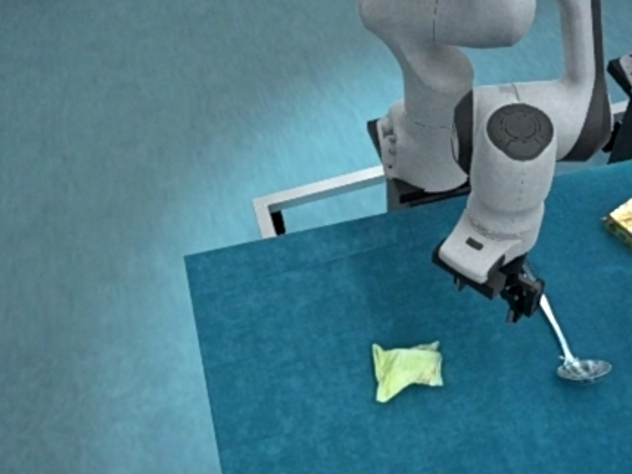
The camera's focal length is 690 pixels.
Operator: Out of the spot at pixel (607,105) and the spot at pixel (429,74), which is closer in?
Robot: The spot at pixel (607,105) is nearer the lens.
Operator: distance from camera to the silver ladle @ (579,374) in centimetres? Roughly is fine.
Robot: Depth: 102 centimetres.
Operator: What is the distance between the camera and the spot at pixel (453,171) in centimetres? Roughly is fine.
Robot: Estimated at 122 centimetres.
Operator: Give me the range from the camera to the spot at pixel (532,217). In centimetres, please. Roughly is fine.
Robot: Roughly 80 centimetres.
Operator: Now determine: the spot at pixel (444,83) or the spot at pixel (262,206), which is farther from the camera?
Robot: I think the spot at pixel (262,206).
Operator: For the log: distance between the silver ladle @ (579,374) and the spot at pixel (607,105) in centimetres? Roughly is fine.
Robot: They're about 41 centimetres apart.
